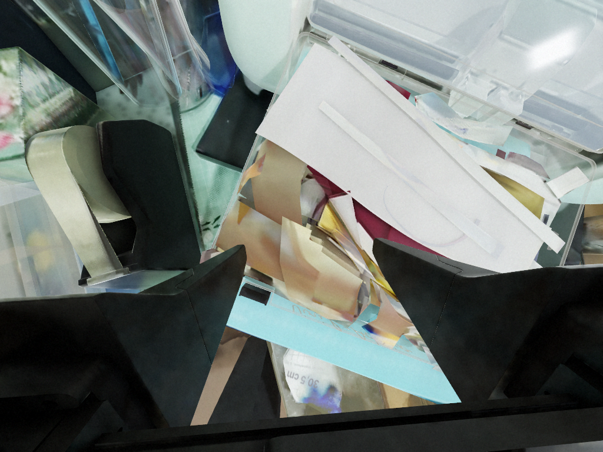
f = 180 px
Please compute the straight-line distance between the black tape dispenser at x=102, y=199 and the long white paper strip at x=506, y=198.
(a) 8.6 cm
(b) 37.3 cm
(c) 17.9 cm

b

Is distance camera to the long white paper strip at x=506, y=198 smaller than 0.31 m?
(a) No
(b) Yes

b

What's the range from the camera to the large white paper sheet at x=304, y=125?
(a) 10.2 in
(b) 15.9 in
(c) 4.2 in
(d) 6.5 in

d

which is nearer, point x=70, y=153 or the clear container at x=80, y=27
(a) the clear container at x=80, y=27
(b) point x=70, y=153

b

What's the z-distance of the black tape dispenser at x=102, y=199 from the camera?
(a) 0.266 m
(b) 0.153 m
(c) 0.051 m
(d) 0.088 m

b

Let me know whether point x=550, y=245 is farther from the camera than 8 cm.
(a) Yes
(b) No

a

